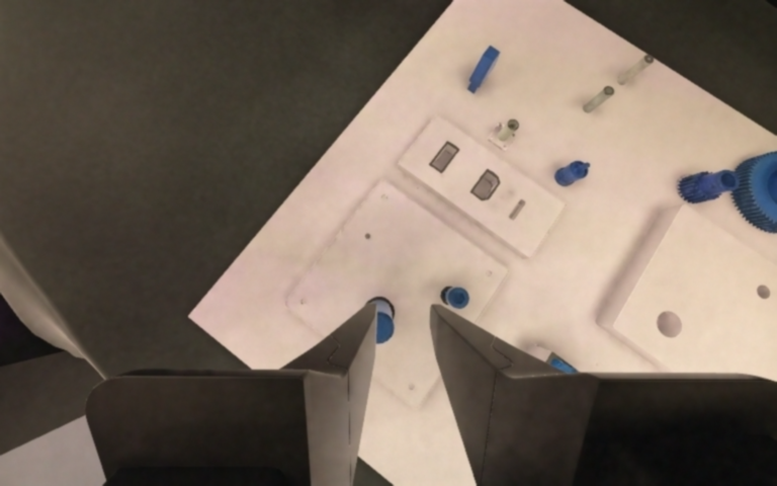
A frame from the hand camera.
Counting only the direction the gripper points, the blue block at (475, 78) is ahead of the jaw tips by 10.4 cm.
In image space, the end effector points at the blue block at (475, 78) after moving up.
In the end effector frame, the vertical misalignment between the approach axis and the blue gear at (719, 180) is 6.1 cm up.
